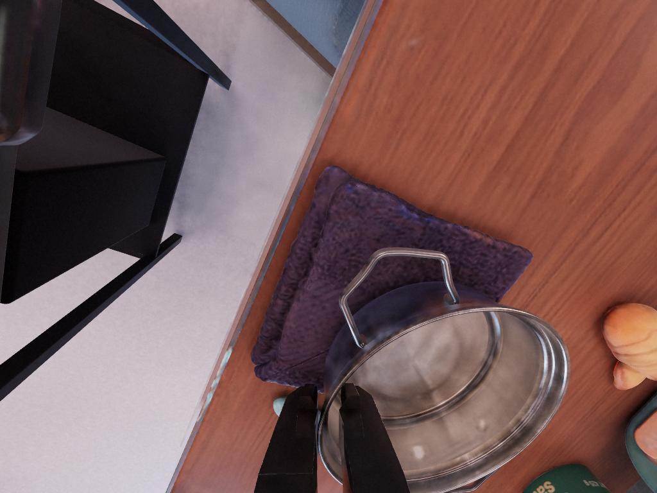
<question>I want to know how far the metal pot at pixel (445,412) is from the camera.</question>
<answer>approx. 5.6 inches</answer>
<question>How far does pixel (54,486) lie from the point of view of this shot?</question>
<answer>approx. 44.7 inches</answer>
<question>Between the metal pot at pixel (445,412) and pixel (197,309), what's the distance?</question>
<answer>approx. 37.2 inches</answer>
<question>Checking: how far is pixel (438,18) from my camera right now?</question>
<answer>approx. 3.8 inches</answer>
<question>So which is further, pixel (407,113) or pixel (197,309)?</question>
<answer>pixel (197,309)</answer>
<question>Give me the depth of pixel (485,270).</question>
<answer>approx. 4.9 inches</answer>
